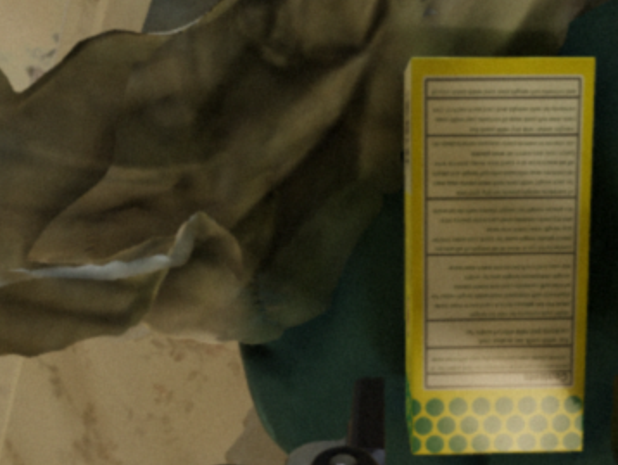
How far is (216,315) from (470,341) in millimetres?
77

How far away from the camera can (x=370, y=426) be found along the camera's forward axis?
133 millimetres

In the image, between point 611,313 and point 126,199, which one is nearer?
point 611,313

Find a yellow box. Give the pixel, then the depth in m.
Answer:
(492, 286), 0.164 m

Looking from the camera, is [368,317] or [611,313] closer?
[611,313]

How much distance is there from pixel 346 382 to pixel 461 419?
0.061 metres

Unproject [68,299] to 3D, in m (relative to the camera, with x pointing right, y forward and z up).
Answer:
(-0.047, 0.136, -0.013)

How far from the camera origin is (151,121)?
189 millimetres

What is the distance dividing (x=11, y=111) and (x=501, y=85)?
0.114 metres

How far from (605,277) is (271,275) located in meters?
0.102

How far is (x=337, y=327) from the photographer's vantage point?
0.225 m

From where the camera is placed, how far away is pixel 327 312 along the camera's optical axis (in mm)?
227

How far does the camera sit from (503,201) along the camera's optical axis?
0.161m

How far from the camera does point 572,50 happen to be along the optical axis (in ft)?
0.572

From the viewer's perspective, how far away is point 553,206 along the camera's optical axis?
0.526 ft

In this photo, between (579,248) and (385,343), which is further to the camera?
(385,343)

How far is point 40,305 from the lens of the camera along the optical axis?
0.133 metres

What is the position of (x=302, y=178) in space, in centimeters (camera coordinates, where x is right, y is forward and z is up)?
(-0.2, 20.7, 1.6)
